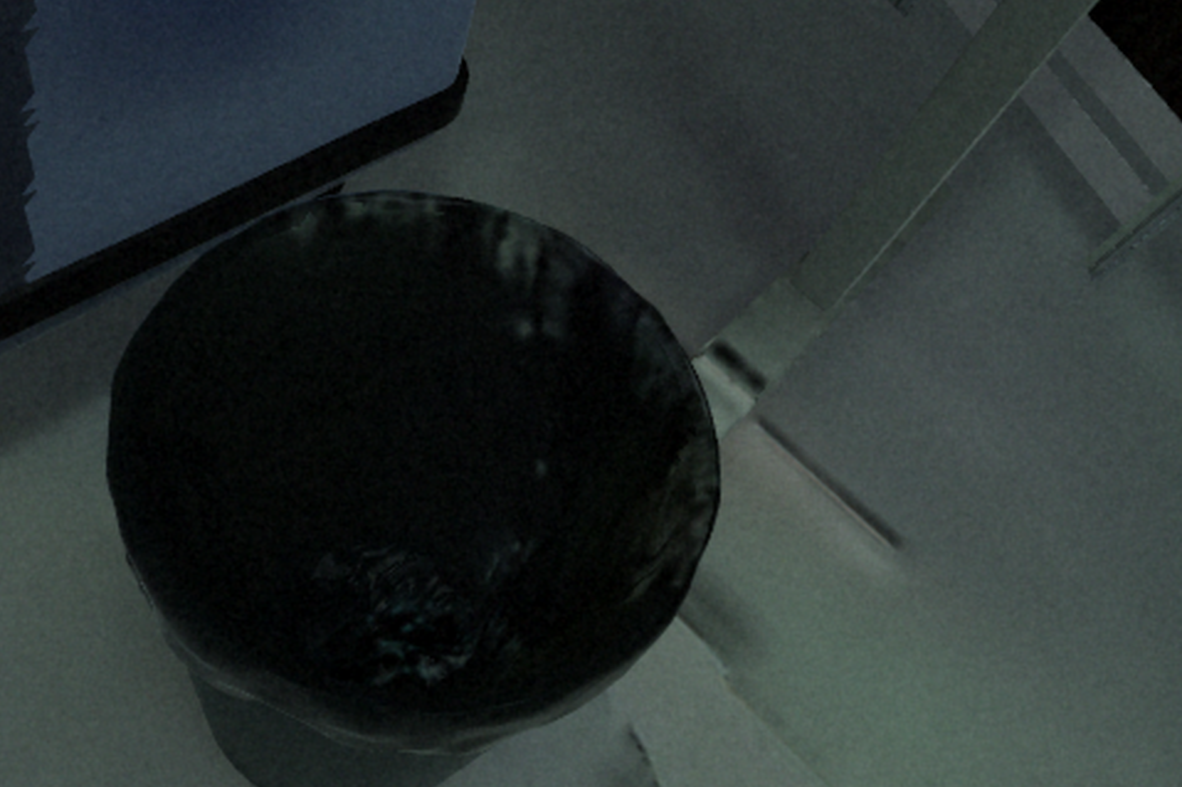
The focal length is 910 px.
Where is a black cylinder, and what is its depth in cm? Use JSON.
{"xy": [381, 615], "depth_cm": 57.5}
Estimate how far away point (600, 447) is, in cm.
45.9
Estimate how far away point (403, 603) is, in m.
0.582
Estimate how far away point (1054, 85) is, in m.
1.166
